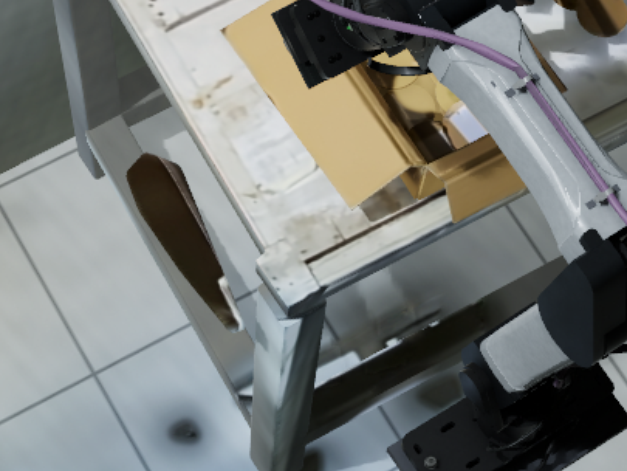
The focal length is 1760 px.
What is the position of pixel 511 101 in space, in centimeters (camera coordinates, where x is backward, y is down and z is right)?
(-121.3, -9.2, 13.7)

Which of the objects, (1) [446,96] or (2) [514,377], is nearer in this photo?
(2) [514,377]

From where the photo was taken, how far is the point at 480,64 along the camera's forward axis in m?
1.217

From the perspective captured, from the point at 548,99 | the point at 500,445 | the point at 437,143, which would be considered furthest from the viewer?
the point at 437,143

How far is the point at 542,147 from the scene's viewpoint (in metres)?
1.206

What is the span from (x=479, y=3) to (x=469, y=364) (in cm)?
38.3

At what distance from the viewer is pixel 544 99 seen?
120.7 cm

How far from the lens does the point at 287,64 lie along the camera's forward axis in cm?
173.0

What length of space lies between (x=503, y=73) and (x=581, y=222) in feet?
0.383

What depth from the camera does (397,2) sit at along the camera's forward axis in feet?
4.051

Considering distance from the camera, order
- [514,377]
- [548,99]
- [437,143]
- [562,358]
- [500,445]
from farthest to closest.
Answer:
[437,143], [500,445], [514,377], [562,358], [548,99]

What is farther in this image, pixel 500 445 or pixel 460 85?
pixel 500 445

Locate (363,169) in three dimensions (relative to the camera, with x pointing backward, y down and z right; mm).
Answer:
(-1685, -63, 47)

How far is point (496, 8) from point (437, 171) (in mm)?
449

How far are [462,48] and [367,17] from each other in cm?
7.2

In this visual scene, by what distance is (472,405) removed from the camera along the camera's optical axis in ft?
5.271

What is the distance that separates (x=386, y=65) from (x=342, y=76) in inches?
11.97

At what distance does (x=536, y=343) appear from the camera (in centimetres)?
138.1

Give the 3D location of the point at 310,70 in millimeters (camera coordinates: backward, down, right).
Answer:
(-1420, -133, -2)

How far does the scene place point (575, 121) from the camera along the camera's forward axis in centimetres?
121.5

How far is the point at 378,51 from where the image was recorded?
1409 mm

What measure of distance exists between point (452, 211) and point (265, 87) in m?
0.224

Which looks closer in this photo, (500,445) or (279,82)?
(500,445)
